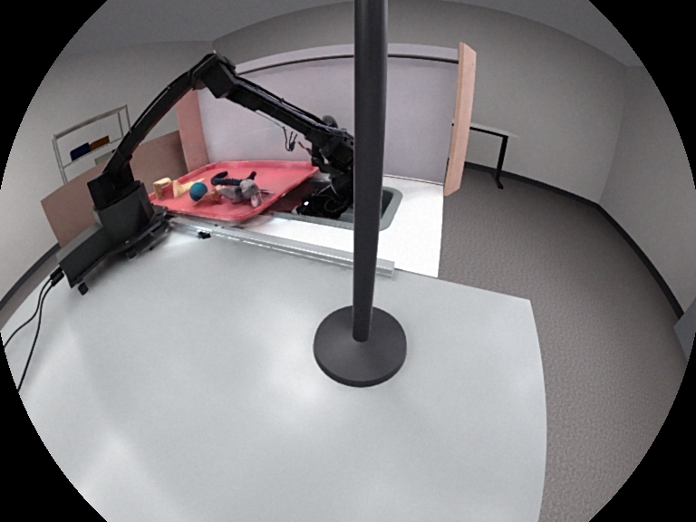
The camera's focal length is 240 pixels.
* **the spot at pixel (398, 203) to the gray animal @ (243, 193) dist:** 11 in
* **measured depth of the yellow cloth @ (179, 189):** 19 in
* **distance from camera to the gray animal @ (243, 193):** 15 in
